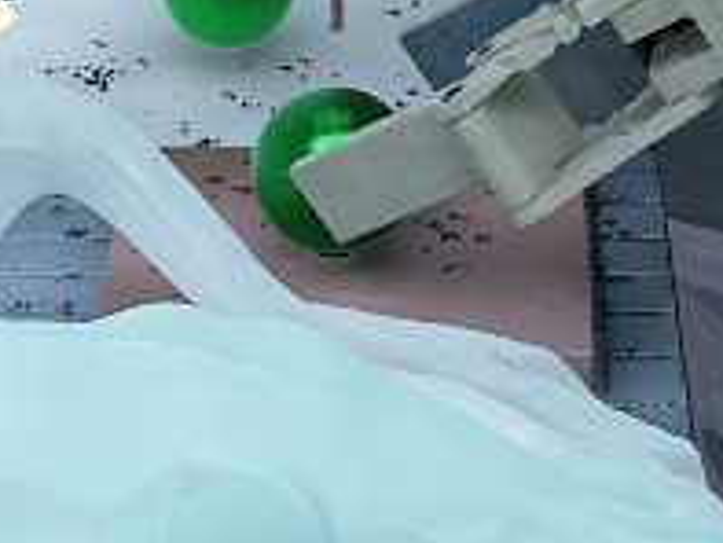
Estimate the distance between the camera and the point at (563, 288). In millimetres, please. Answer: 810 millimeters
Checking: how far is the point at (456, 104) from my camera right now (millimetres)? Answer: 730 millimeters
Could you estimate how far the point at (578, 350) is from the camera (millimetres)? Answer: 783 millimeters
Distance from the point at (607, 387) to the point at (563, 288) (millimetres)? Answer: 31 millimeters
